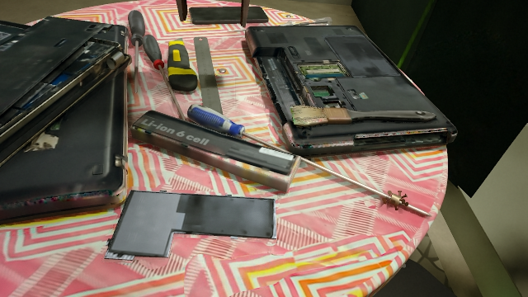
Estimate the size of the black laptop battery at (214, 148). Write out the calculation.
Physical size ≈ 20.5 cm
Edge pixels: (134, 121), (294, 175)
Size in pixels = √((294 - 134)² + (175 - 121)²) = 169 px
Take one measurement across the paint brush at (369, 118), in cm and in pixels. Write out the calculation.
Physical size ≈ 17.4 cm
Edge pixels: (292, 115), (423, 121)
Size in pixels = √((423 - 292)² + (121 - 115)²) = 131 px
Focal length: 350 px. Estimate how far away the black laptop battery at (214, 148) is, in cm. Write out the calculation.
Depth = focal length · physical size / size in pixels = 350 · 20.5 / 169 = 42.5 cm
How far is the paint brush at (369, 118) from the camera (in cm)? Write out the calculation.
Depth = focal length · physical size / size in pixels = 350 · 17.4 / 131 = 46.5 cm
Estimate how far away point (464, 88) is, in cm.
111.7
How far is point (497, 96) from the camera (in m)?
1.015
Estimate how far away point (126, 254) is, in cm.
31.7
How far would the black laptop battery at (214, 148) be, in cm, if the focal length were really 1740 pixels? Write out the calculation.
Depth = focal length · physical size / size in pixels = 1740 · 20.5 / 169 = 211.1 cm
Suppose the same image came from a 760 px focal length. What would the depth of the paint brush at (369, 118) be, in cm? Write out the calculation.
Depth = focal length · physical size / size in pixels = 760 · 17.4 / 131 = 100.9 cm
